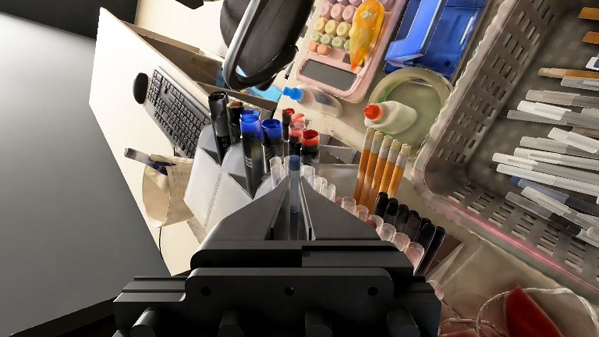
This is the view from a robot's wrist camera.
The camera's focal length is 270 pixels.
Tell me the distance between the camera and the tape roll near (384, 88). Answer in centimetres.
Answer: It's roughly 30.7 cm from the lens.
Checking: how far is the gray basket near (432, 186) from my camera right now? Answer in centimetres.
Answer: About 24.0 cm.
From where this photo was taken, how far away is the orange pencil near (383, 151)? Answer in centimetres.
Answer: Looks like 20.9 cm.
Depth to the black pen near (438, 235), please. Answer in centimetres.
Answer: Depth: 15.3 cm.
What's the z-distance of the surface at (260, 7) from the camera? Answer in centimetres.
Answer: Depth: 66.6 cm.
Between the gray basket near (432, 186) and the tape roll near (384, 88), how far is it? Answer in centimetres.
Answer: My estimate is 12.9 cm.
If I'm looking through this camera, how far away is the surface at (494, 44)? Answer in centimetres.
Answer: The surface at (494, 44) sits about 20.4 cm away.
